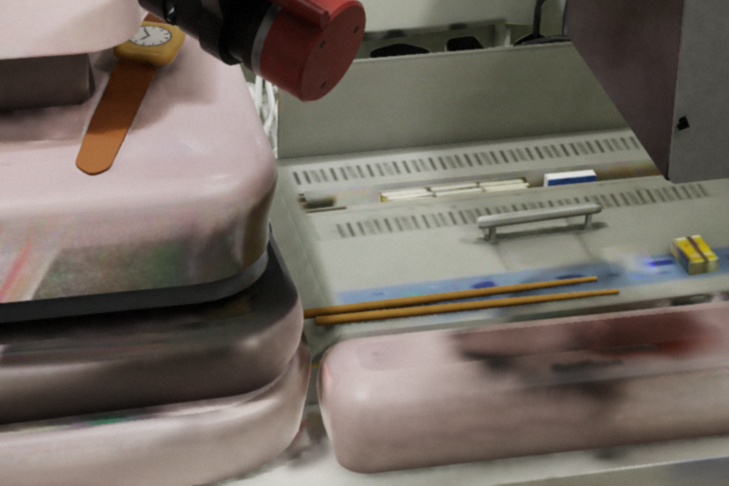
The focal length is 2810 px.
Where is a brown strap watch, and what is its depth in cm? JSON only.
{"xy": [160, 50], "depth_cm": 184.1}
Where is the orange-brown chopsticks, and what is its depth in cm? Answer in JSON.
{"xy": [385, 315], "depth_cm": 190.5}
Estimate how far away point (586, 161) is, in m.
2.11
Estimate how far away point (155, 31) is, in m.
1.86
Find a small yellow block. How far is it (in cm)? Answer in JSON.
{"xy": [703, 260], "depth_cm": 197.0}
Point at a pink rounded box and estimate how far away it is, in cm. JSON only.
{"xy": [623, 401], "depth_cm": 185.7}
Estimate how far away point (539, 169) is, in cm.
209.5
